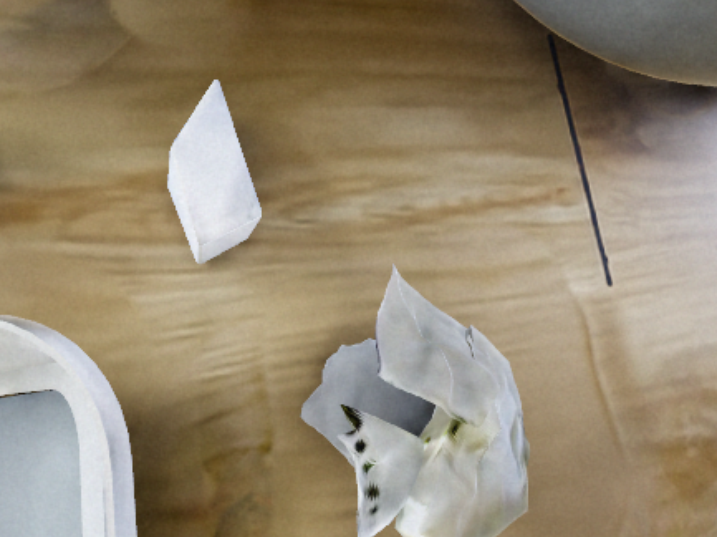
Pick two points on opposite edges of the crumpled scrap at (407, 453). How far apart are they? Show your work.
Physical size ≈ 8.9 cm
Opposite edges: (357, 518), (493, 344)
Size in the image = √((493 - 357)² + (518 - 344)²) = 221 px
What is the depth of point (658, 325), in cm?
33.8
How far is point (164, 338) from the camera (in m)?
0.262
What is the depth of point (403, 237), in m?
0.310
